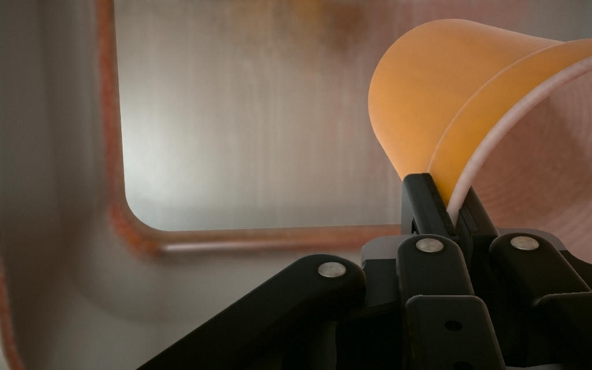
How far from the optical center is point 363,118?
1.134ft

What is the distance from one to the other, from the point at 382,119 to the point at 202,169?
0.135 meters

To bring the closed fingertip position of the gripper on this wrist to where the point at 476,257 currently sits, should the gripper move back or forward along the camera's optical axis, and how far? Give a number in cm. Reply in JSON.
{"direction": "back", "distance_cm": 3.7}

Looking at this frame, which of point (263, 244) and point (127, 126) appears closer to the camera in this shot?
point (127, 126)

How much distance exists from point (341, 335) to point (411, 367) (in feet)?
0.079

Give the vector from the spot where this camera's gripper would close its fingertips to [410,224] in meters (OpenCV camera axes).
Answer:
(-0.008, 0.004, -0.015)

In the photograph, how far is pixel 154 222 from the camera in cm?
35.0

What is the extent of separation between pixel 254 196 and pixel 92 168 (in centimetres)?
8.0

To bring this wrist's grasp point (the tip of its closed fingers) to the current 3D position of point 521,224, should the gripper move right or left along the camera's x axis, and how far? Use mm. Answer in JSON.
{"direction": "right", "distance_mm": 40}

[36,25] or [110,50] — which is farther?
[110,50]

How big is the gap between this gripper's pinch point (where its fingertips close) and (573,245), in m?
0.065

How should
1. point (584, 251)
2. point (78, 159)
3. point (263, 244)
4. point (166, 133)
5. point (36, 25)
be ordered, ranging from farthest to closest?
point (263, 244)
point (166, 133)
point (78, 159)
point (36, 25)
point (584, 251)

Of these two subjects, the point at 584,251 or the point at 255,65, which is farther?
the point at 255,65

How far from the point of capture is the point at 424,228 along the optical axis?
0.141 m

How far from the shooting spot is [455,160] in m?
0.153

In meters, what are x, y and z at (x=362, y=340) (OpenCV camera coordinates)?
(0.012, 0.027, 0.121)

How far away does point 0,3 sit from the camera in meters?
0.226

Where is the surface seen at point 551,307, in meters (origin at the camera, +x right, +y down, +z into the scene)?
(0.038, 0.018, 0.102)

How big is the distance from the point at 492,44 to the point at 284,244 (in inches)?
7.65

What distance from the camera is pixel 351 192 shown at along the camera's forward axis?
361mm

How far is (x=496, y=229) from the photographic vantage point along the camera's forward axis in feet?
0.452

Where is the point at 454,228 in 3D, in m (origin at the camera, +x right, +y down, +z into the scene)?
(0.032, 0.009, 0.139)

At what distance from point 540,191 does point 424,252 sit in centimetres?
12.5

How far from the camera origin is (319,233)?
1.203ft

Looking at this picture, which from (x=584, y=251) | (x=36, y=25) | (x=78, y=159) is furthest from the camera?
(x=78, y=159)

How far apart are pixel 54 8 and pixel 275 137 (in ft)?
0.388

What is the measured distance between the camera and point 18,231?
248 mm
